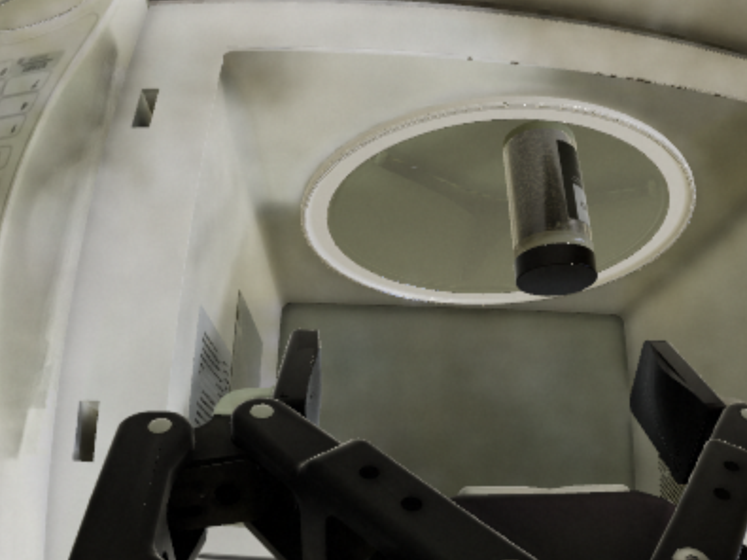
I'm curious how wide the spice bottle at pixel x=536, y=193 is.
~1.6 in
How far is the spice bottle at pixel x=536, y=193 from where the picture was taken?
~12.4 in
